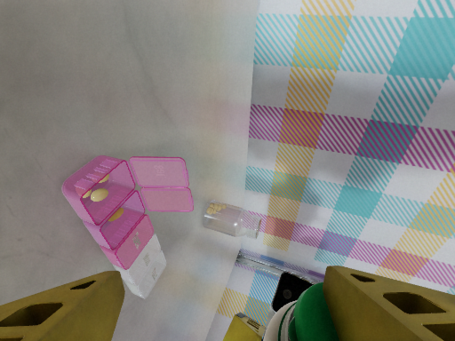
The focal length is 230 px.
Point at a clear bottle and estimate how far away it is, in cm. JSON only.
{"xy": [217, 214], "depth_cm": 37.6}
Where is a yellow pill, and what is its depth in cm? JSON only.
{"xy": [100, 194], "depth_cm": 15.5}
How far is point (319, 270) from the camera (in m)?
0.78
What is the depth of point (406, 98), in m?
0.43
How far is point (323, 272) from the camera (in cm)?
78.2
